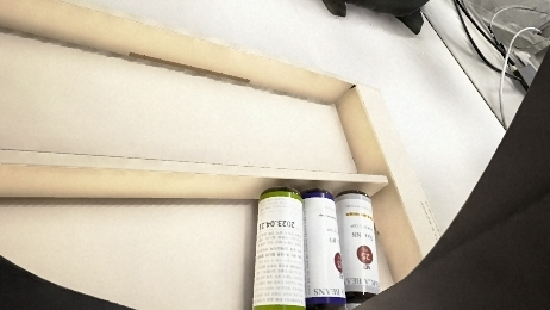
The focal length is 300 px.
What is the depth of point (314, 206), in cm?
16.3
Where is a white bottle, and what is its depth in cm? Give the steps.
Pixel: (285, 224)
Opposite edges: (256, 256), (303, 256)
Size in pixels = 303 - 256 = 47 px
Real size ≈ 2.2 cm
Depth = focal length × real size / size in pixels = 300 × 2.2 / 47 = 14.0 cm
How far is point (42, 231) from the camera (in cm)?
11.6
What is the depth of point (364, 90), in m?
0.25
